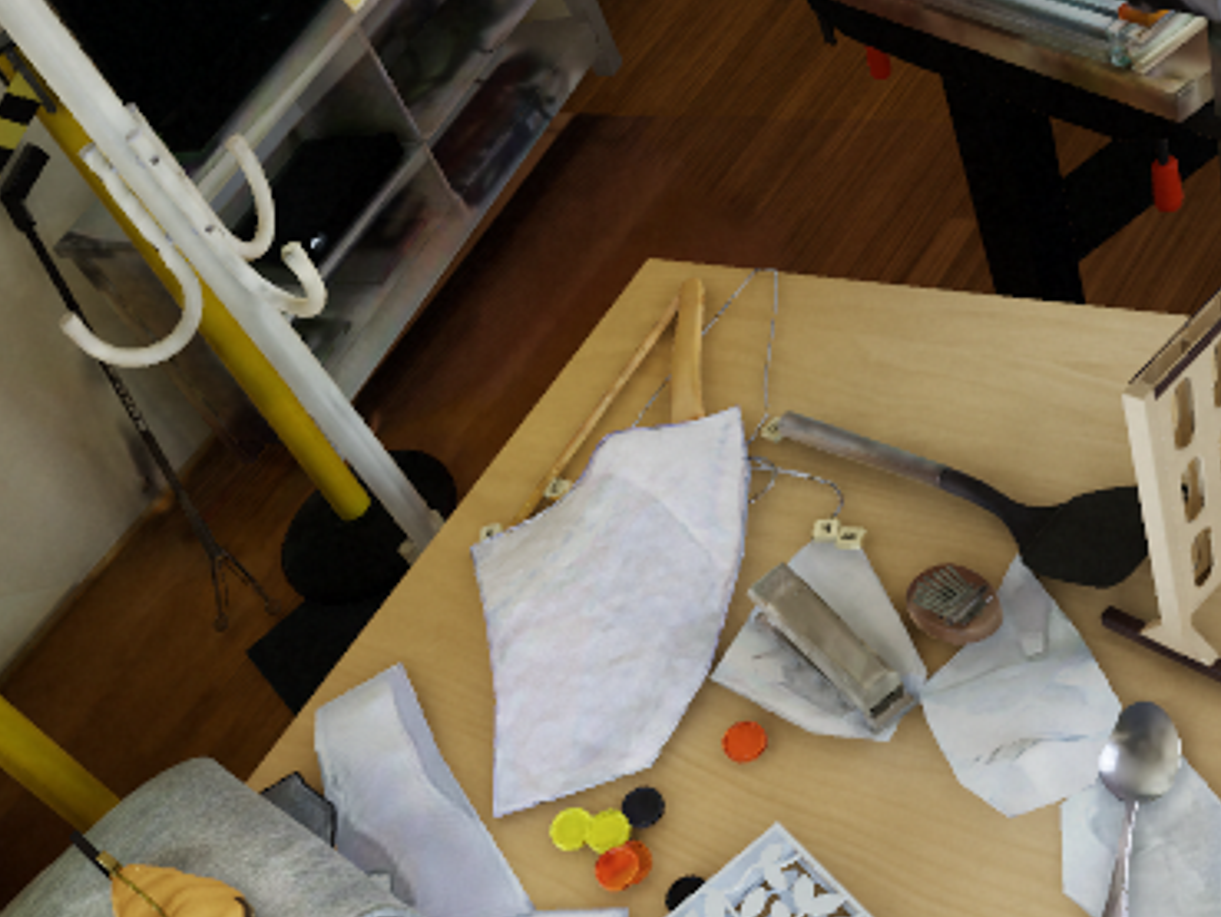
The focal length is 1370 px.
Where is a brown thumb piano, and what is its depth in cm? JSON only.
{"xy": [971, 610], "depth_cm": 93.9}
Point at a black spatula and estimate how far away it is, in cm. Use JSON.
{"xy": [1096, 557], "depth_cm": 90.4}
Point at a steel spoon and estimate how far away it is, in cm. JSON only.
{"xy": [1136, 739], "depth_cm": 84.4}
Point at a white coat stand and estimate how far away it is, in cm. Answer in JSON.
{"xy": [107, 127], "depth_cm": 115.8}
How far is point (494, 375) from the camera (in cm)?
264.4
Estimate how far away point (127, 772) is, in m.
2.398
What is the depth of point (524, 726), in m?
1.047
